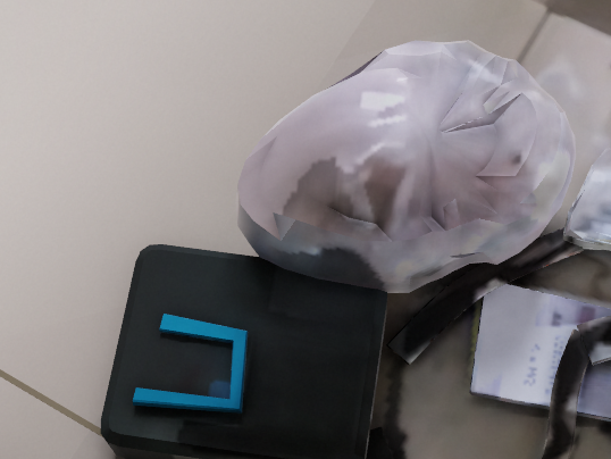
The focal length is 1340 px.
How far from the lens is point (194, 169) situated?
893 millimetres

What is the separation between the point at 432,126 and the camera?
30.48 inches

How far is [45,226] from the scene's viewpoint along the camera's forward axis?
0.880 m

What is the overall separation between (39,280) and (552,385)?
0.331 meters

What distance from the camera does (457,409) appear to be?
81.9cm

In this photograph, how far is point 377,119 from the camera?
769 mm

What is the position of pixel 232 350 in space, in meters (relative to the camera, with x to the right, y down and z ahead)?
(-0.043, 0.071, 0.792)

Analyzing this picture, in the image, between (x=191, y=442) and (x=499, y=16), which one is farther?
(x=499, y=16)

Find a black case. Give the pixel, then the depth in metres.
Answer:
(209, 374), 0.787 metres

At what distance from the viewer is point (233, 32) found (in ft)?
3.070

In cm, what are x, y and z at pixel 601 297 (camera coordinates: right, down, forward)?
(18.5, 4.2, 84.5)

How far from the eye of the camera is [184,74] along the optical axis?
0.923 metres

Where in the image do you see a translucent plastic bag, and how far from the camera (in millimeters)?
(346, 159), 764 millimeters

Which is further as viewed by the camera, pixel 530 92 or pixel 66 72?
pixel 66 72

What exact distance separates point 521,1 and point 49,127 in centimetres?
33.7

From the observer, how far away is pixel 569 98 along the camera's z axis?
0.904 meters

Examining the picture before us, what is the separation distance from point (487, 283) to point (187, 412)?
8.12 inches

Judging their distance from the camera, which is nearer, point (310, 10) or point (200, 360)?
point (200, 360)

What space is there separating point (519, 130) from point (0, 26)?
1.273 feet
